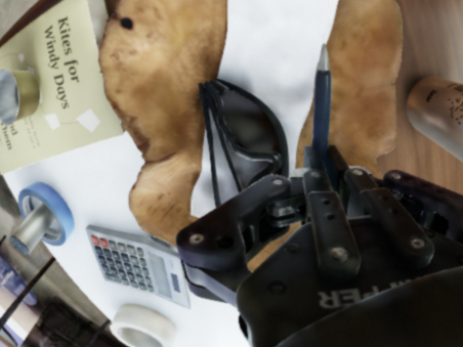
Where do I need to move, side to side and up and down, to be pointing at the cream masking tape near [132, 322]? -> 22.8 cm left and 30.1 cm down in the gripper's frame.
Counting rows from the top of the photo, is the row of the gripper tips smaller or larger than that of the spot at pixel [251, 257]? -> The row number is smaller for the gripper tips.
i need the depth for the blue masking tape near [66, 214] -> Maybe 28.6 cm.
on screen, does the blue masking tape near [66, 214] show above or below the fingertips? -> In the image, the blue masking tape near [66, 214] is below the fingertips.
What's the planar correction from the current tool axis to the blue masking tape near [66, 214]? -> The alignment correction needed for the blue masking tape near [66, 214] in gripper coordinates is 28.9 cm left and 12.0 cm down.
